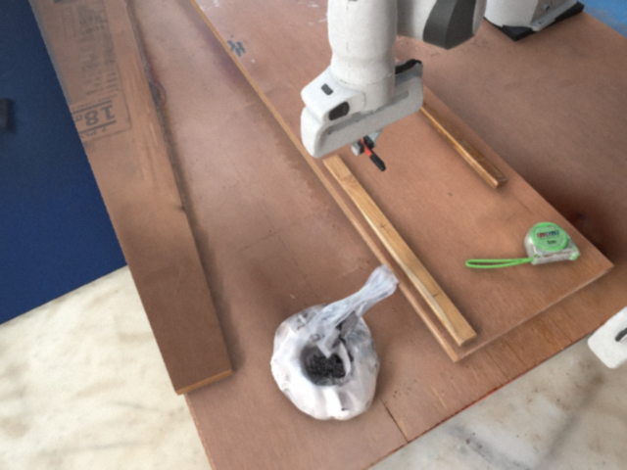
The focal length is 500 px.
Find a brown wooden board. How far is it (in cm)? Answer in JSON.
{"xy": [121, 145], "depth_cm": 106.2}
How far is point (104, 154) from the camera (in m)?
1.052
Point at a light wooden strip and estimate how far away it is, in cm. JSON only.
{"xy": [403, 259], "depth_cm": 81.1}
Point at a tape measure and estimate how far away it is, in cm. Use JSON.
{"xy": [543, 243], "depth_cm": 78.4}
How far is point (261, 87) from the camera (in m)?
1.094
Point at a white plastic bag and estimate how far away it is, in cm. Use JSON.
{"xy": [310, 371], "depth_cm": 74.6}
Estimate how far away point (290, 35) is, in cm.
118.8
